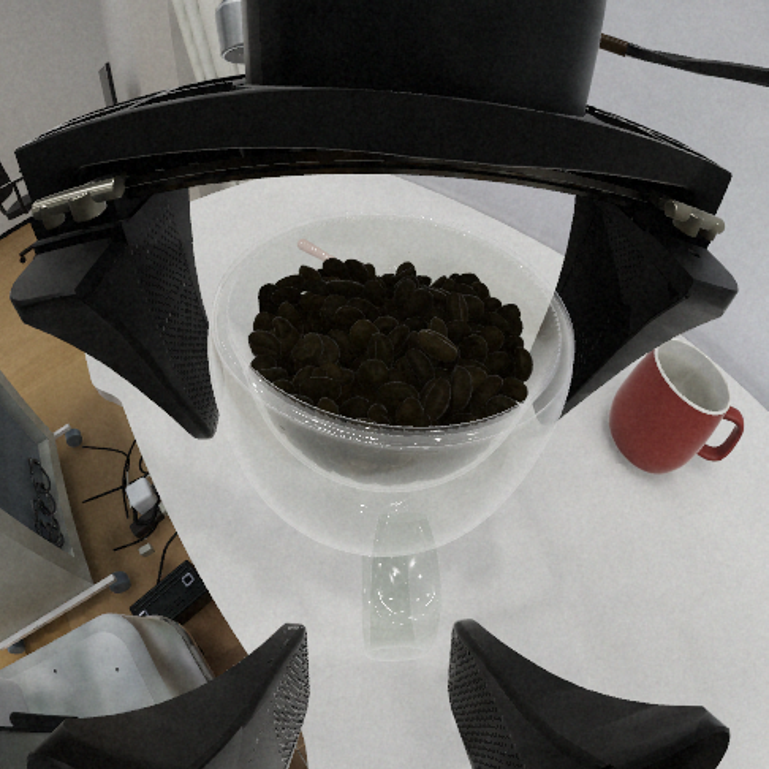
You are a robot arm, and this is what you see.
the red cup at pixel (x=647, y=435) approach-axis distance ahead of gripper = 16.1 cm
the point at (x=320, y=613) side relative to gripper (left/right) = left
the red cup at pixel (x=647, y=435) left/right from fingers = right: 21.5 cm
